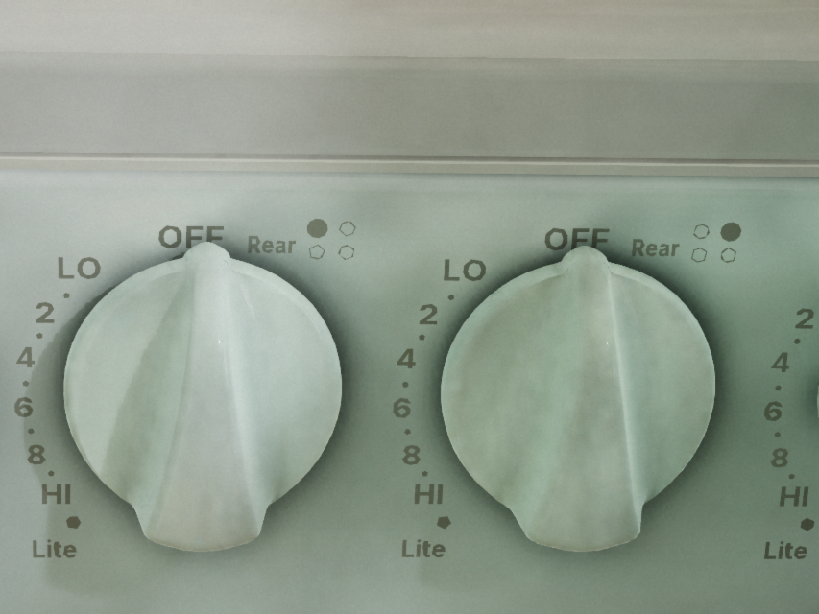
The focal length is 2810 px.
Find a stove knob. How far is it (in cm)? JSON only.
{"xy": [215, 427], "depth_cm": 49.5}
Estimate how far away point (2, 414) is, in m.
0.524
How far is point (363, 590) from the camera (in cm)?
54.4
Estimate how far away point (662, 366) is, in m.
0.515
